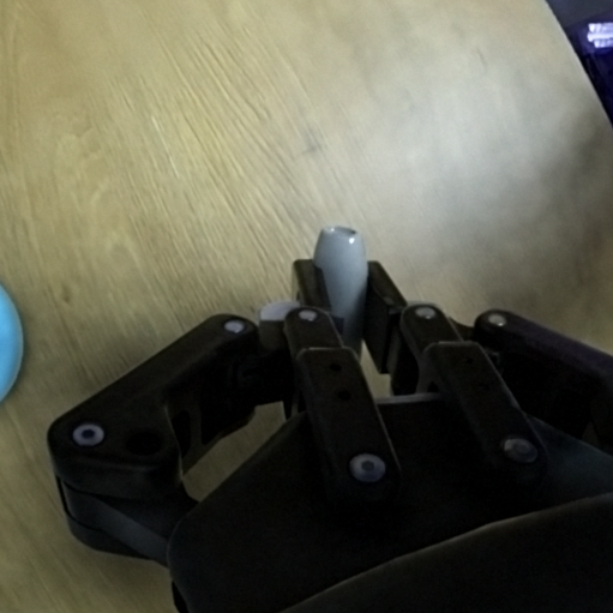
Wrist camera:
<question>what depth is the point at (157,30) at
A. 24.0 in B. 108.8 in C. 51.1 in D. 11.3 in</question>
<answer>D. 11.3 in</answer>
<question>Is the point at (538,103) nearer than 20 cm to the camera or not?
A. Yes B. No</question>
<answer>B. No</answer>
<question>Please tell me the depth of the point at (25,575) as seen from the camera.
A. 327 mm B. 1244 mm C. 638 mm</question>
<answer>A. 327 mm</answer>
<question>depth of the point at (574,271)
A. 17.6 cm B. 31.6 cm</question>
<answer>B. 31.6 cm</answer>
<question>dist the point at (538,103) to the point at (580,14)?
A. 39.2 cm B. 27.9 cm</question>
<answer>B. 27.9 cm</answer>
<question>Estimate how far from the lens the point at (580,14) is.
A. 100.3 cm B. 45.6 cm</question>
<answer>B. 45.6 cm</answer>
